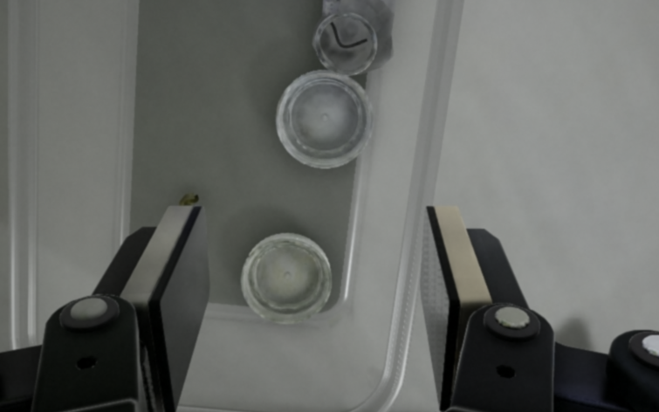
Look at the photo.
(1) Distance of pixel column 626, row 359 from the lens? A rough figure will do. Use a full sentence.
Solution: By my estimate, pixel column 626, row 359 is 3 in from the camera.
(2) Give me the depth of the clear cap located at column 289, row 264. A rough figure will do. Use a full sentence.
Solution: The clear cap located at column 289, row 264 appears at a camera distance of 10 in.
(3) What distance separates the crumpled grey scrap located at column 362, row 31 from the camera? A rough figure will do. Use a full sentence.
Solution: The camera depth at the crumpled grey scrap located at column 362, row 31 is 8 in.
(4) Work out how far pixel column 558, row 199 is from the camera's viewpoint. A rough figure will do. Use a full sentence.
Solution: Looking through the camera, pixel column 558, row 199 is about 9 in away.
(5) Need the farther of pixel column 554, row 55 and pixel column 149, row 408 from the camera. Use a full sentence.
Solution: Of pixel column 554, row 55 and pixel column 149, row 408, the one sitting further away is pixel column 554, row 55.
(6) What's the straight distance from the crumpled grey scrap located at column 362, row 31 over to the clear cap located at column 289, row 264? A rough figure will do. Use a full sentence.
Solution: The crumpled grey scrap located at column 362, row 31 and the clear cap located at column 289, row 264 are 3 in apart.
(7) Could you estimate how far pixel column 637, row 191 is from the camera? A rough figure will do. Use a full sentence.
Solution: The range from the camera to pixel column 637, row 191 is 9 in.
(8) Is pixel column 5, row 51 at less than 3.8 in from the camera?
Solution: No
